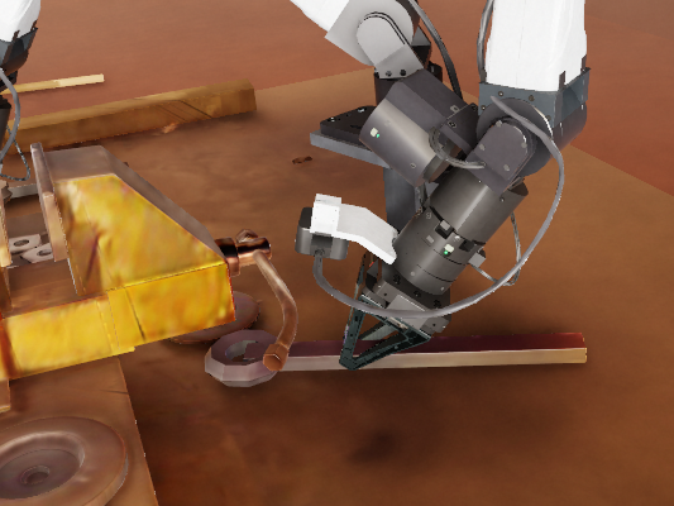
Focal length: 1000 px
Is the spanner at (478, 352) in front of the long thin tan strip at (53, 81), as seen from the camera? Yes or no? Yes
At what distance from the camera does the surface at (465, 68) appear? Roughly 163.8 cm
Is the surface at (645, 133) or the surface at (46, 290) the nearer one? The surface at (46, 290)
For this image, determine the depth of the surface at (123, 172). Roughly 64.2 cm
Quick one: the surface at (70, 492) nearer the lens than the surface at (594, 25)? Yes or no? Yes
